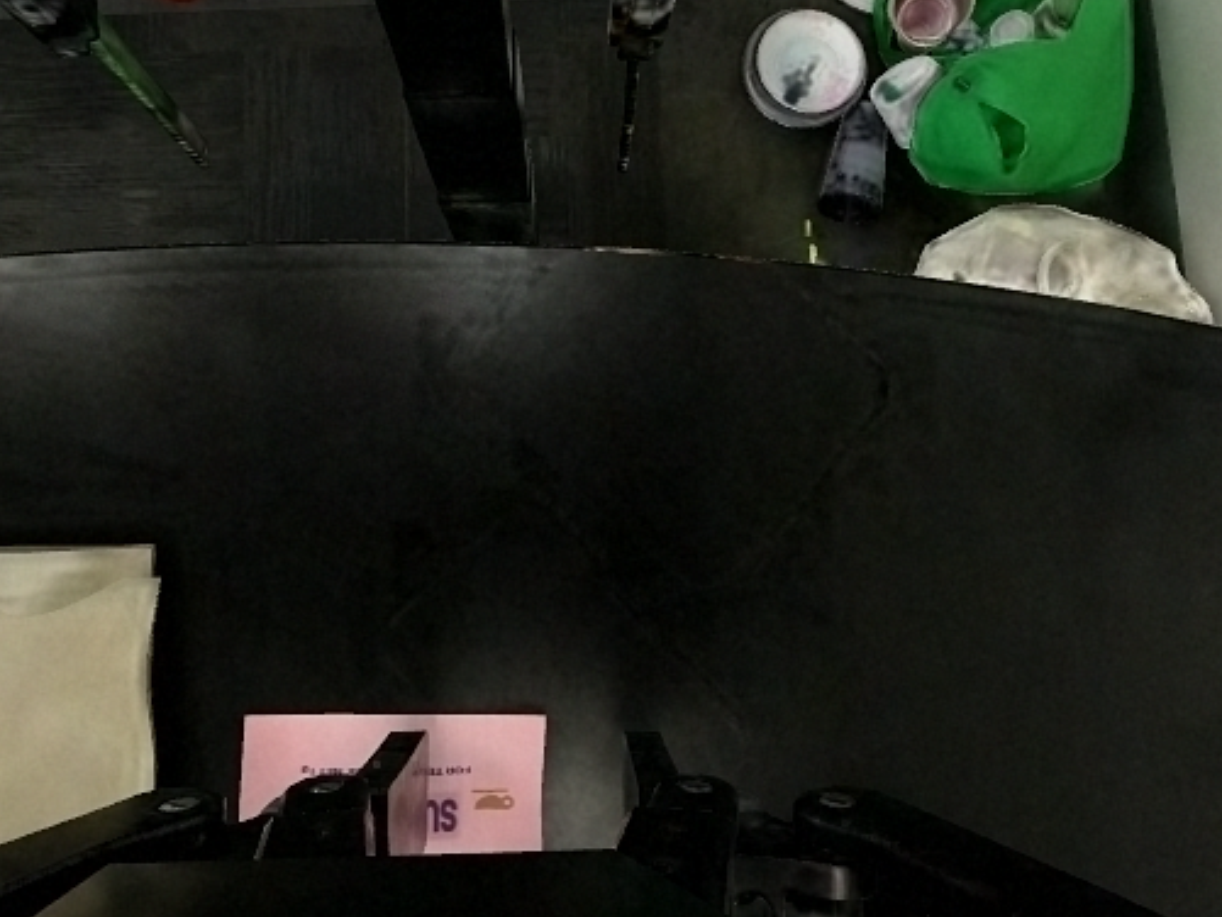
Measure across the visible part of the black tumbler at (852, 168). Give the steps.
Actual size ≈ 16.6 cm
Endpoints: (848, 224), (857, 102)
Apparent size = sqrt((857 - 848)^2 + (224 - 102)^2) = 122 px
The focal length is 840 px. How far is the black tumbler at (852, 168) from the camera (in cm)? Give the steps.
Distance = focal length * actual size / apparent size = 840 * 16.6 / 122 = 114.3 cm
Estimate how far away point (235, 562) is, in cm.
17.8
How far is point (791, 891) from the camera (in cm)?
10.7
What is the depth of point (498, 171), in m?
0.67
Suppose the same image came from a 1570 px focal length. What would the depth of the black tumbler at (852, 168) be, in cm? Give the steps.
Distance = focal length * actual size / apparent size = 1570 * 16.6 / 122 = 213.6 cm
